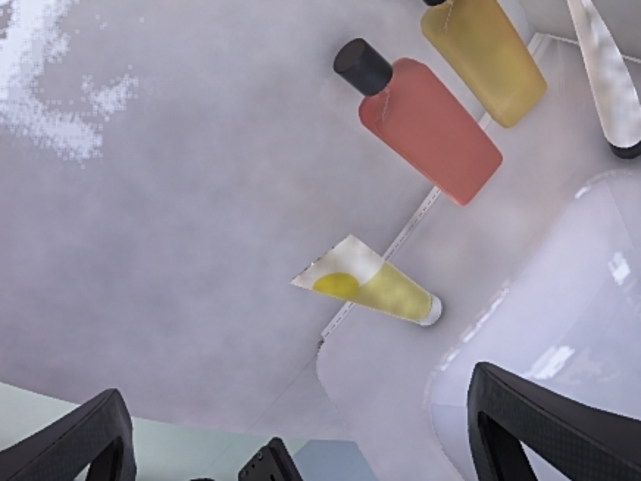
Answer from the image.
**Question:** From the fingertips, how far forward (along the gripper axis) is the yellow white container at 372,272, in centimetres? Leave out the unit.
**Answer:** 20.0

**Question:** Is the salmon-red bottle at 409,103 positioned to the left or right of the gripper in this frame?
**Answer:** right

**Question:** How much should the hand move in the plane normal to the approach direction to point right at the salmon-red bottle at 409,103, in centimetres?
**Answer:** 9.9 to the right and 5.4 up

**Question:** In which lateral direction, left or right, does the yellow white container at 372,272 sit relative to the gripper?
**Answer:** right

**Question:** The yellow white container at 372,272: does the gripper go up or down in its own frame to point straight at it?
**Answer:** down

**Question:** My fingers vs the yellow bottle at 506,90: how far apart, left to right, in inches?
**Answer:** 8.4 to the right

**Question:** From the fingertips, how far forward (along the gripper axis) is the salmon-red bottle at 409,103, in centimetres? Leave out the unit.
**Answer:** 23.8

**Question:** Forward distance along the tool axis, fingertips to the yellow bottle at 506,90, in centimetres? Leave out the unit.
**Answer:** 28.4

